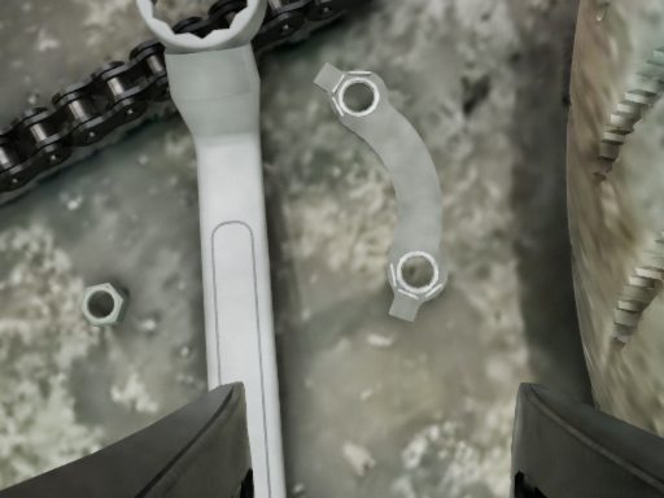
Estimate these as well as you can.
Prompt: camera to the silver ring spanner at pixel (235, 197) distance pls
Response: 10.5 inches.

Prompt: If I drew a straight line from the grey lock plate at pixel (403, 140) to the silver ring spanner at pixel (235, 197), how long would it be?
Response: 2.5 inches.

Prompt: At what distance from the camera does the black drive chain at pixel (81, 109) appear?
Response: 10.7 inches.

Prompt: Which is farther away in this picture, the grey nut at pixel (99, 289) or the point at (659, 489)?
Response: The grey nut at pixel (99, 289).

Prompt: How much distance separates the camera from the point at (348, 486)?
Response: 10.4 inches.

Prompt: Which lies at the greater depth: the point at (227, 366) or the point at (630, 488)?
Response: The point at (227, 366).

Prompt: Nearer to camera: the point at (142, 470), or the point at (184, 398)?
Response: The point at (142, 470).

